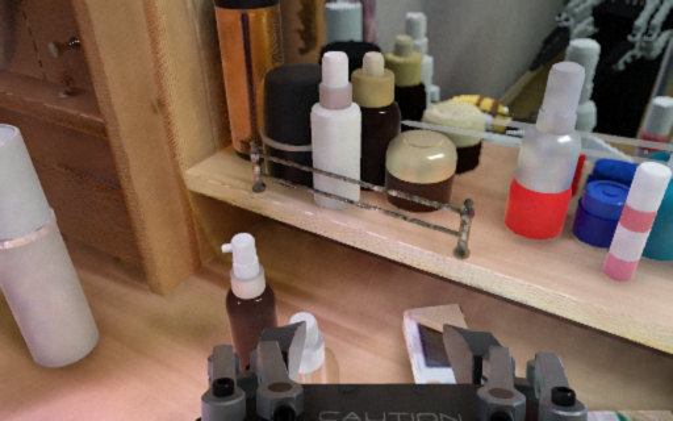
depth reading for the spot at (67, 361)	38.0 cm
the tall white bottle at (30, 286) distance to camera	34.1 cm
the red-based bottle at (550, 138) distance to camera	30.7 cm
distance camera to the white cosmetic bottle at (343, 129)	34.0 cm
farther from lens, the spot at (32, 73) or the thin metal rail at (464, 224)	the spot at (32, 73)
farther one between the spot at (345, 38) and the blue jar at (585, 232)	the spot at (345, 38)
